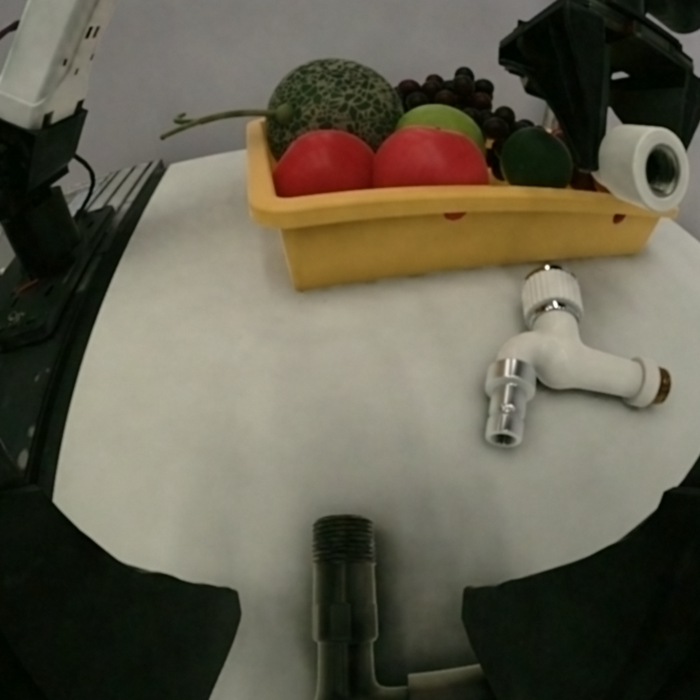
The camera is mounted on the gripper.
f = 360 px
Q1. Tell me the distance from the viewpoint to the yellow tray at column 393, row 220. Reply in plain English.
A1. Relative to the camera, the yellow tray at column 393, row 220 sits at a depth of 18.6 cm.

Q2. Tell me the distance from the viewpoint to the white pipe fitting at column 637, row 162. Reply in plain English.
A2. Relative to the camera, the white pipe fitting at column 637, row 162 sits at a depth of 9.4 cm.

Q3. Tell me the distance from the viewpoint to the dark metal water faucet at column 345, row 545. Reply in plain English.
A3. Relative to the camera, the dark metal water faucet at column 345, row 545 sits at a depth of 9.8 cm.

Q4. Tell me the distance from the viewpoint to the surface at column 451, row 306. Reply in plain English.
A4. Relative to the camera, the surface at column 451, row 306 sits at a depth of 20.4 cm.

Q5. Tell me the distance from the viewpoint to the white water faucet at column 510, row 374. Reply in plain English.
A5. Relative to the camera, the white water faucet at column 510, row 374 sits at a depth of 14.1 cm.

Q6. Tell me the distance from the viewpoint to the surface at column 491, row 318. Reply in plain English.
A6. Relative to the camera, the surface at column 491, row 318 sits at a depth of 19.8 cm.

